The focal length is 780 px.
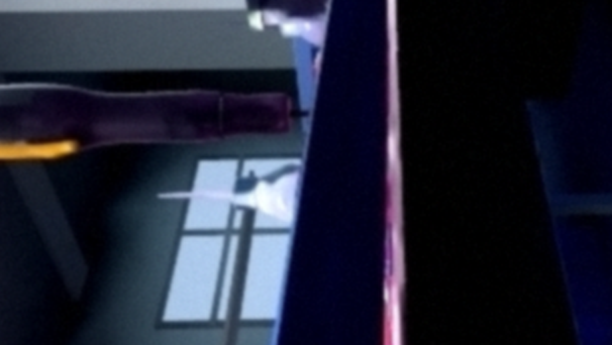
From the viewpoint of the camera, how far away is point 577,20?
1.180 ft

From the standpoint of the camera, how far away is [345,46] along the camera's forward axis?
4.09 inches

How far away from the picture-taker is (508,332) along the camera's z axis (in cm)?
13.8

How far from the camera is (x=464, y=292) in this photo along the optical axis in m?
0.144

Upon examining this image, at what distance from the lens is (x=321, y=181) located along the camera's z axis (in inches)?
3.23

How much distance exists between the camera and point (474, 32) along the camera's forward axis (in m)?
0.200

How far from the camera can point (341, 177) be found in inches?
3.45
